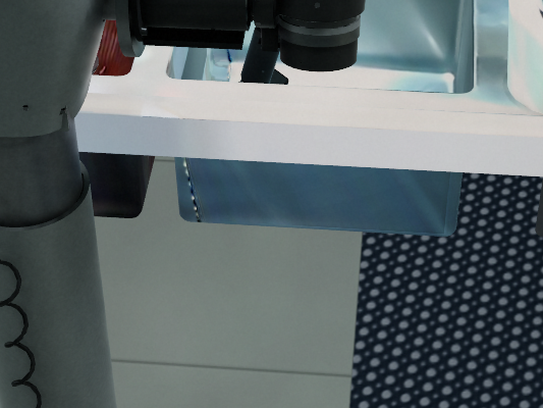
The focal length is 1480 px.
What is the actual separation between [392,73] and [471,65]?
45.7 cm

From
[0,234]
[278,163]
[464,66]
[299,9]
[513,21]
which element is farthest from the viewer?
[464,66]

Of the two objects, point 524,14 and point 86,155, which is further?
point 86,155

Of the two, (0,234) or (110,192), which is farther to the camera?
(110,192)

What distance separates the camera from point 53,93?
69.45 inches

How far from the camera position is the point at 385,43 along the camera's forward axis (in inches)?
105.59

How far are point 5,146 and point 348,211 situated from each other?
69.0cm

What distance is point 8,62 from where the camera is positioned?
5.654ft

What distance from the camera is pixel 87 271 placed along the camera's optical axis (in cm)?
204.7

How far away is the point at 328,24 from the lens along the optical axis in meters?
1.713

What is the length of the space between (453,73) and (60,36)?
45.32 inches

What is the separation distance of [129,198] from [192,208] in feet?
0.334

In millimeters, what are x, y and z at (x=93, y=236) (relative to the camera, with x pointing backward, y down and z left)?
(-2042, 44, 247)

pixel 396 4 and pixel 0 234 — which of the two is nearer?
pixel 0 234

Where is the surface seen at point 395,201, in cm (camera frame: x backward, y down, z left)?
(-233.4, -0.4, -19.6)

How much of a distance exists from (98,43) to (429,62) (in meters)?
1.041

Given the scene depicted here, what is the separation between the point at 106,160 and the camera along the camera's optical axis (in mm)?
2334

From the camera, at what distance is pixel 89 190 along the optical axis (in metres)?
1.996

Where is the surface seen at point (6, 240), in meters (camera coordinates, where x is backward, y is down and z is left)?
(-1.943, 0.048, 0.349)

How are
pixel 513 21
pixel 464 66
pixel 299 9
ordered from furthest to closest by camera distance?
pixel 464 66 → pixel 513 21 → pixel 299 9

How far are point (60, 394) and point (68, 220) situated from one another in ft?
1.056

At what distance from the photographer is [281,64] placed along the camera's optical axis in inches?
107.48

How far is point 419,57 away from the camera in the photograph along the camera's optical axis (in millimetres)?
2696
